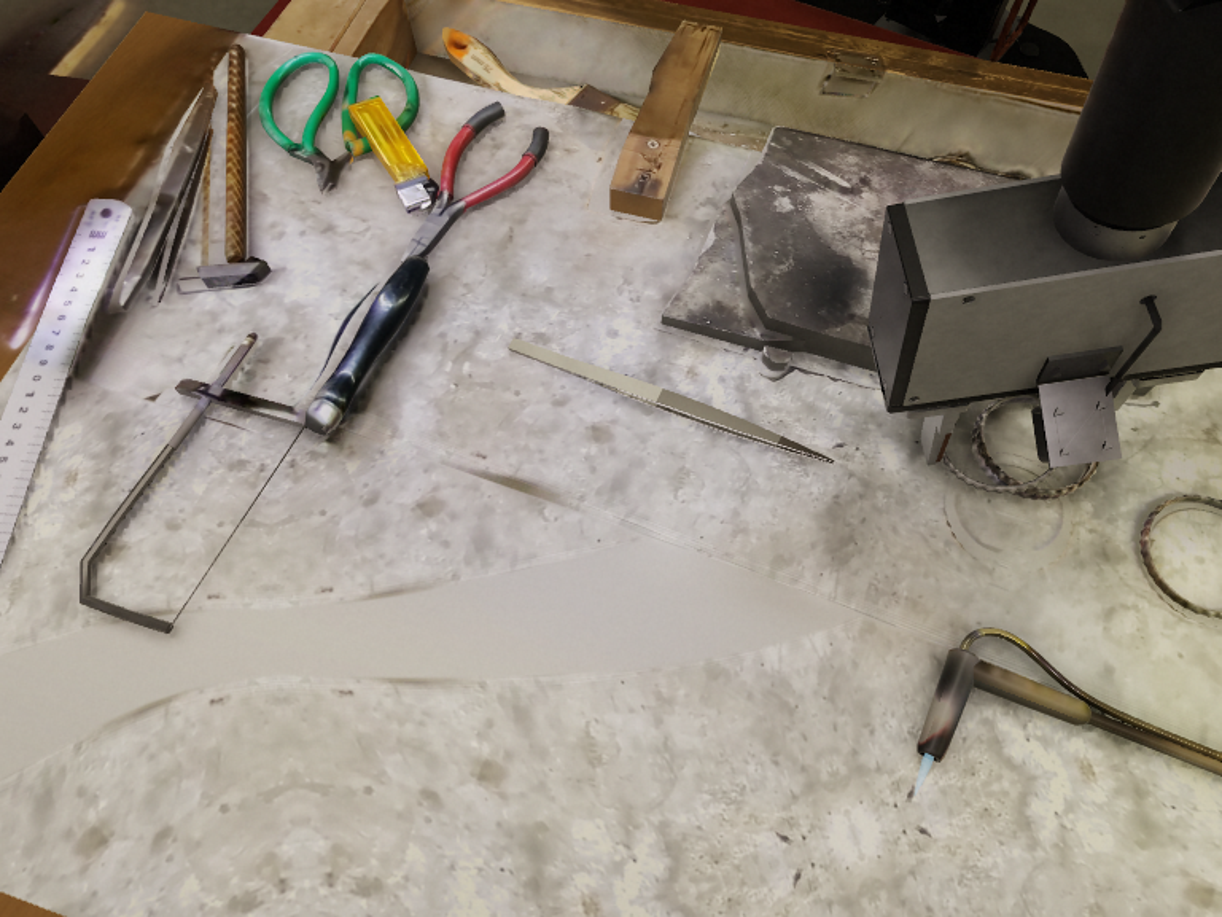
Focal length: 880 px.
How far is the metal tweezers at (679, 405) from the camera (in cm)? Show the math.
True size ~ 19.0 cm
Opposite edges: (510, 342), (833, 463)
Size in the image = sqrt((833 - 510)**2 + (463 - 342)**2) = 345 px
Distance = focal length * true size / size in the image = 880 * 19.0 / 345 = 48.5 cm
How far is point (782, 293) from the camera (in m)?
0.492
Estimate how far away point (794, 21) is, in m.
1.111
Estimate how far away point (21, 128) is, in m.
1.176
